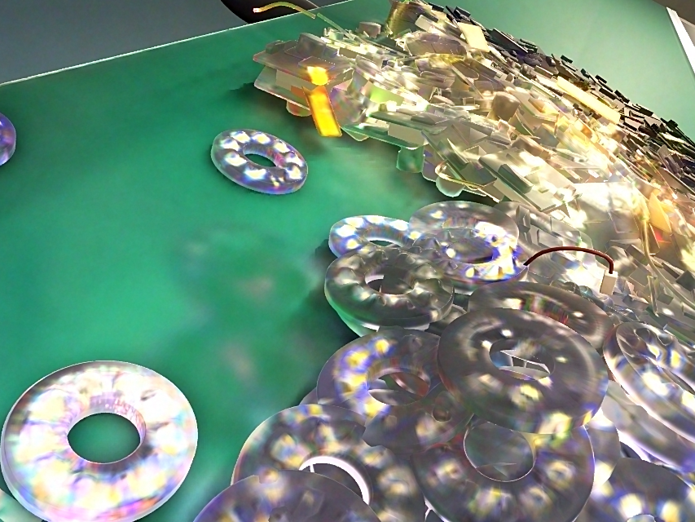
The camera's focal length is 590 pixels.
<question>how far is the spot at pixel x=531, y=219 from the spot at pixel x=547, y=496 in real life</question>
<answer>About 5.5 inches</answer>
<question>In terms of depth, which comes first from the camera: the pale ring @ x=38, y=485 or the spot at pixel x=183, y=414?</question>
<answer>The pale ring @ x=38, y=485</answer>
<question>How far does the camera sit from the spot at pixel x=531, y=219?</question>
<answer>About 9.5 inches</answer>
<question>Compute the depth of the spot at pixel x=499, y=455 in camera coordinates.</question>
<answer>About 5.3 inches</answer>
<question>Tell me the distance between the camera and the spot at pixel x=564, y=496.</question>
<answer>About 4.9 inches</answer>
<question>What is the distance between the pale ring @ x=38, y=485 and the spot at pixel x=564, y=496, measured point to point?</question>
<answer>About 4.3 inches</answer>
